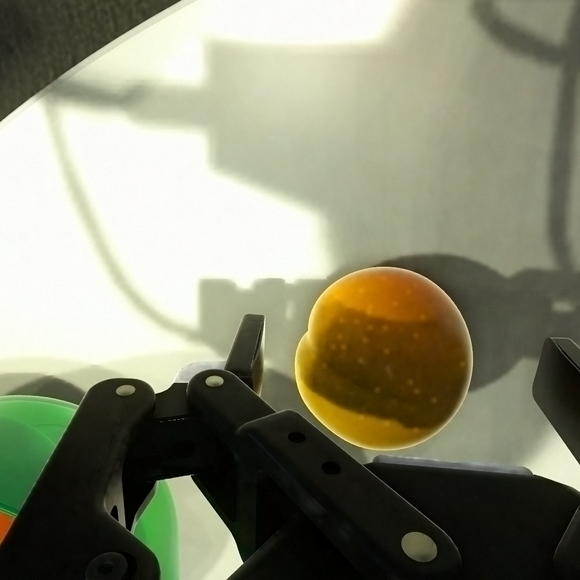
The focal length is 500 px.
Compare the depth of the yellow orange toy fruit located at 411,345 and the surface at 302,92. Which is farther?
The surface at 302,92, I'd say.
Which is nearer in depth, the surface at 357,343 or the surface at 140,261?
Should be the surface at 357,343.
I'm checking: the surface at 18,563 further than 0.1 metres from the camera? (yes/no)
no
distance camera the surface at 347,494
Somewhere near 0.076 metres.
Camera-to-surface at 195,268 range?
Approximately 0.194 metres.
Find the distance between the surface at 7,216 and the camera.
Maybe 0.191 metres.
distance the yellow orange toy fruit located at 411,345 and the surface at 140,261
Best guess: 0.109 metres.
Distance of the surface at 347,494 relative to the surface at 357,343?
~0.074 metres
